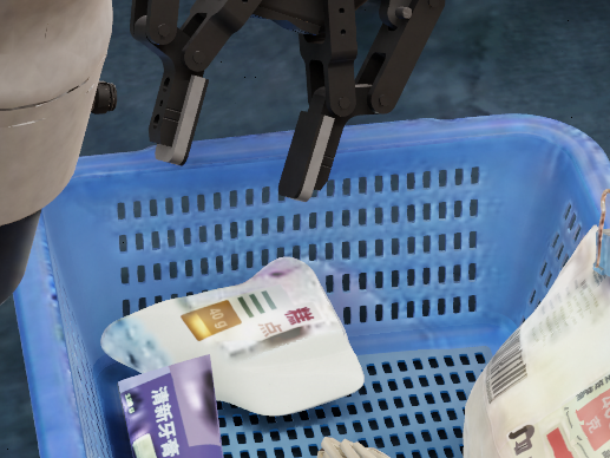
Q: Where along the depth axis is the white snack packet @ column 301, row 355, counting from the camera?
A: approx. 117.5 cm
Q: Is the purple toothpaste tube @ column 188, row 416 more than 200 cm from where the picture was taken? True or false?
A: false
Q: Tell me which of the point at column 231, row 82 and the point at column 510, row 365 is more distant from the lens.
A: the point at column 231, row 82
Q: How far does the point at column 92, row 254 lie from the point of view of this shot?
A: approx. 117.5 cm
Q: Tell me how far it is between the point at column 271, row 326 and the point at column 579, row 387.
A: approx. 17.2 cm
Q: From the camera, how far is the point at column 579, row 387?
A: approx. 106.1 cm
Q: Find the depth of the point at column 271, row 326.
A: approx. 117.5 cm
